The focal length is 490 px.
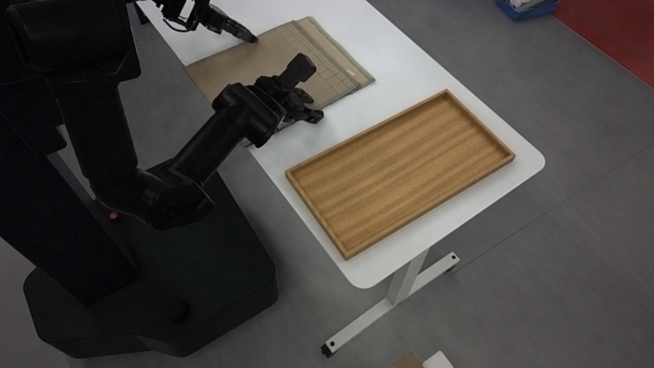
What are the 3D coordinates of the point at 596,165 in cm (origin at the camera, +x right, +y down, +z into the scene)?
(121.6, -8.2, 219.5)

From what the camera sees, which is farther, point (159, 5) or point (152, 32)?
point (152, 32)

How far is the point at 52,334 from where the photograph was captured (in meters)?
1.408

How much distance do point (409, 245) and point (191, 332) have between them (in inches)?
29.53

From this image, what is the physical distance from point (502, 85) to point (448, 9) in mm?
624

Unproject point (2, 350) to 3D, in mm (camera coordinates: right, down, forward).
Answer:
(-1124, 577, 1690)

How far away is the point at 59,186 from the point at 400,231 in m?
0.750

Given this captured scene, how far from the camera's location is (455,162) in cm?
119.4

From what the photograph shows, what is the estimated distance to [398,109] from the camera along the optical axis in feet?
4.245

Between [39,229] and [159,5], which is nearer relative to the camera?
[39,229]

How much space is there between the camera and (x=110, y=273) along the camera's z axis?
1.398 m

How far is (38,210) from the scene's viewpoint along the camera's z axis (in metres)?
1.068

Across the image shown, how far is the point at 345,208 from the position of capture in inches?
44.06

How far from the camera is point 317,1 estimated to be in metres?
1.528

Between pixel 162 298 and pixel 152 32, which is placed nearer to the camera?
pixel 162 298

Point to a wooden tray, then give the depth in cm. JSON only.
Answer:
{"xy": [435, 202], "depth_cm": 111.2}

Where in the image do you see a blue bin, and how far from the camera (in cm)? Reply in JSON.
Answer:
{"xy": [509, 10], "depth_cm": 272.6}

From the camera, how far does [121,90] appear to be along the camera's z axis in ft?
7.791

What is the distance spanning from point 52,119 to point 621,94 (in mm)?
2536
